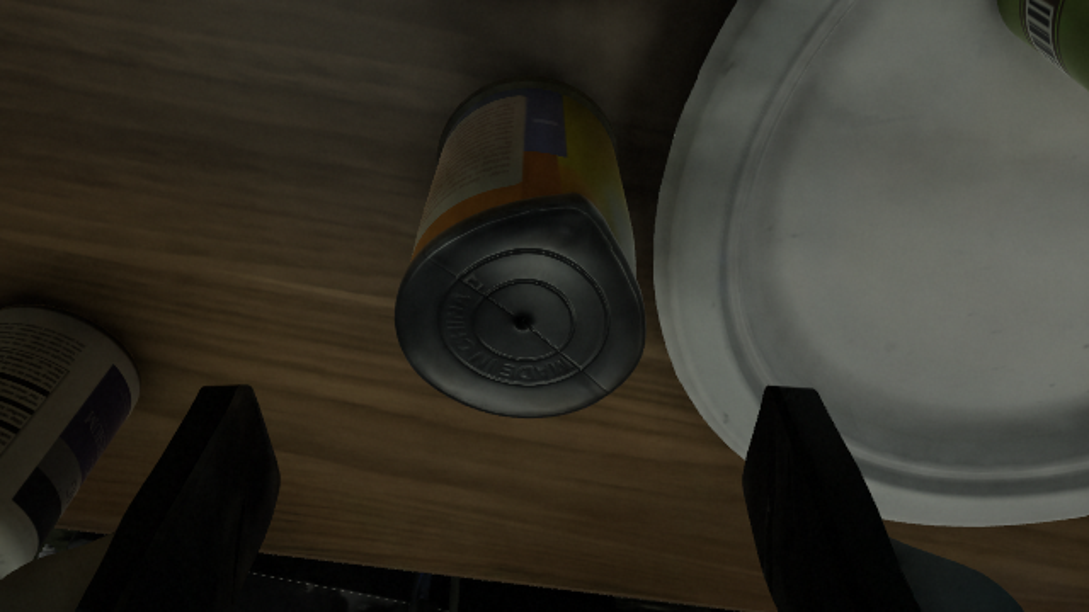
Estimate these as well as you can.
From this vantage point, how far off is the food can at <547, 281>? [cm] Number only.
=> 12
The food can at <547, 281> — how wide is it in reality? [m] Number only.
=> 0.04
